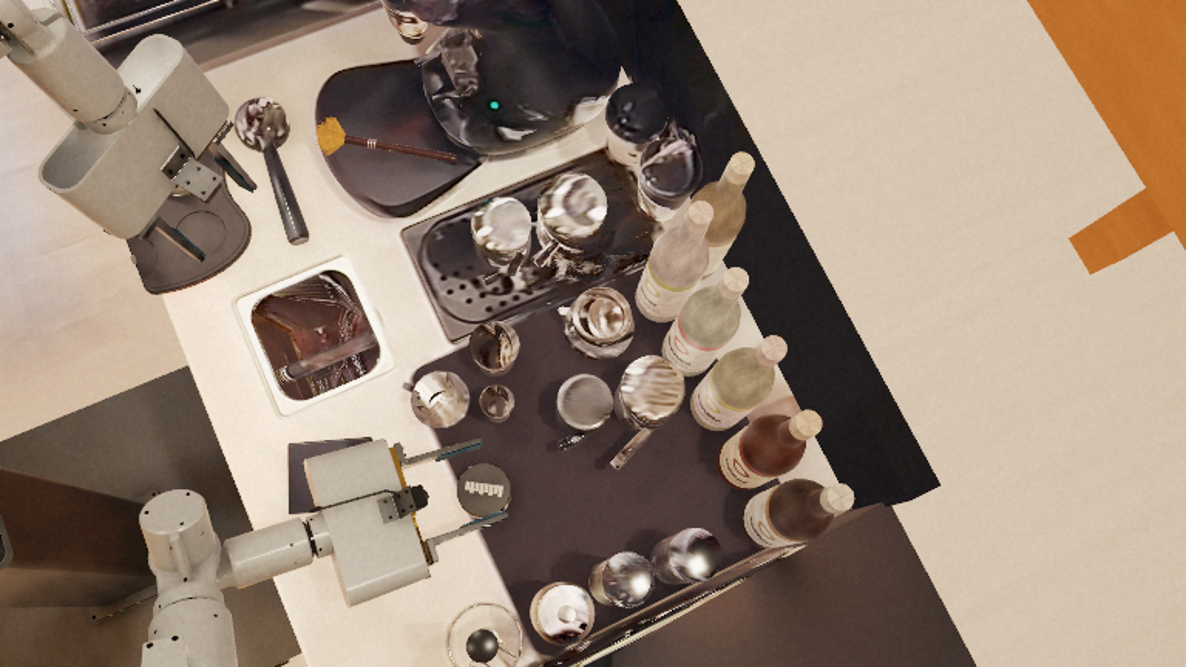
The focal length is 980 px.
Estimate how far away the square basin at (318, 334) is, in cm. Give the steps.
Physical size ≈ 17.2 cm
Edges: (291, 275), (339, 395)
Apparent size = sqrt((339 - 291)^2 + (395 - 275)^2) = 129 px
Depth = focal length * physical size / apparent size = 980 * 17.2 / 129 = 130.7 cm
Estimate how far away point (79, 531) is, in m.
1.394
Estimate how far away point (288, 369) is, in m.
1.259
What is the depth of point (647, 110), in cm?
125.5
